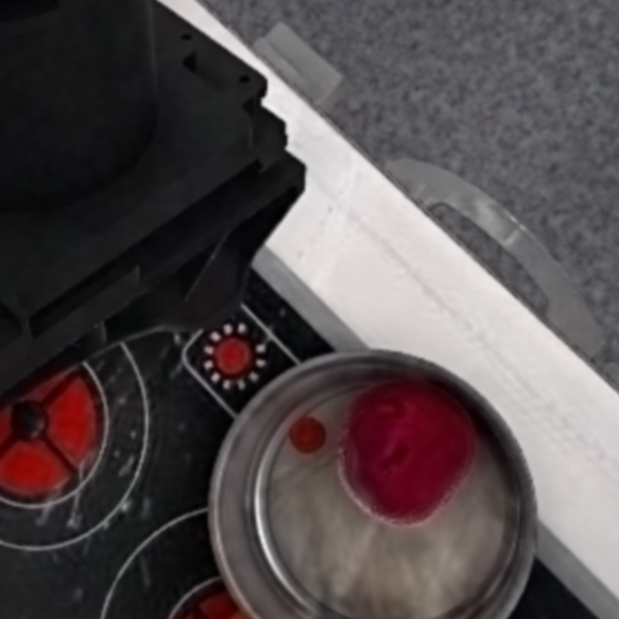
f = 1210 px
<question>The point at x=403, y=547 — depth? Reply in plain English.</question>
<answer>Looks like 39.0 centimetres.</answer>
<question>Could you estimate how far the silver metal pan located at x=368, y=595 is from the camera? Reply in plain English.</question>
<answer>Depth: 39.2 centimetres.</answer>
<question>What distance separates the silver metal pan located at x=368, y=595 from the red toy food located at x=405, y=438? Reply in plain English.</question>
<answer>That's roughly 7.0 centimetres.</answer>
<question>Guess how far the red toy food located at x=405, y=438 is from the lens. Reply in plain English.</question>
<answer>The depth is 35.0 centimetres.</answer>
<question>How far does the point at x=538, y=580 lie from the point of view of this shot? Reply in plain English.</question>
<answer>Maybe 38.1 centimetres.</answer>
